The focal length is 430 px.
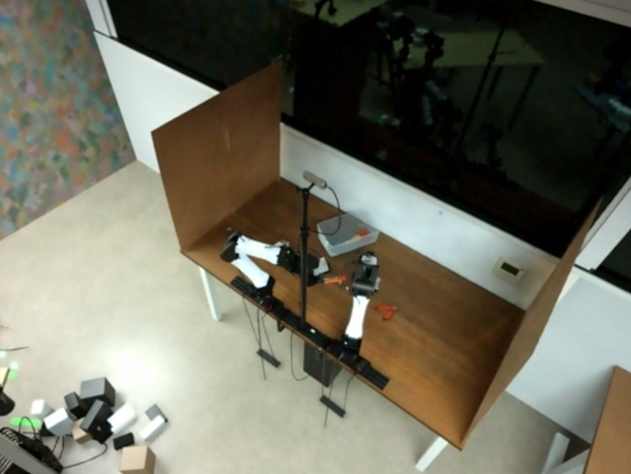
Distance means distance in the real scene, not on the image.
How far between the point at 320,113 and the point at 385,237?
759mm

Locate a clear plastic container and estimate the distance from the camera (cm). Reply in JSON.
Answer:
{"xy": [365, 220], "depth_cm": 247.1}

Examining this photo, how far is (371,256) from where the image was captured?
188.0cm

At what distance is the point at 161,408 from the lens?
248.6 cm

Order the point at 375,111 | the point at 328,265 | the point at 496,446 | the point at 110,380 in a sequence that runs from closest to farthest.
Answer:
1. the point at 328,265
2. the point at 375,111
3. the point at 496,446
4. the point at 110,380

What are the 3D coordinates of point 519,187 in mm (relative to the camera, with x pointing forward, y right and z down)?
(1835, 867, -210)

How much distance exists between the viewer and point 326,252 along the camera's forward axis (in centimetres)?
234.9

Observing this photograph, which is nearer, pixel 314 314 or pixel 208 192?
pixel 314 314

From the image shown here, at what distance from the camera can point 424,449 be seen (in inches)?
93.94

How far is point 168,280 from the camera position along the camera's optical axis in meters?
3.086

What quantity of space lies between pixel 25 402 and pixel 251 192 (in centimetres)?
176.6

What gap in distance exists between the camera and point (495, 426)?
2484mm

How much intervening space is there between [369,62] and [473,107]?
1.643 ft

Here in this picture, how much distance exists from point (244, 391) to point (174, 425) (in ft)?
1.396

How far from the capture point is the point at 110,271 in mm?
3115

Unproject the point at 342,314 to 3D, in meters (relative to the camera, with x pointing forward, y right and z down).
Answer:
(2.091, 0.133, 0.378)

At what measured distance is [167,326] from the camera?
2.838m

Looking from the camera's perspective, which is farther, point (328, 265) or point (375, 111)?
point (375, 111)
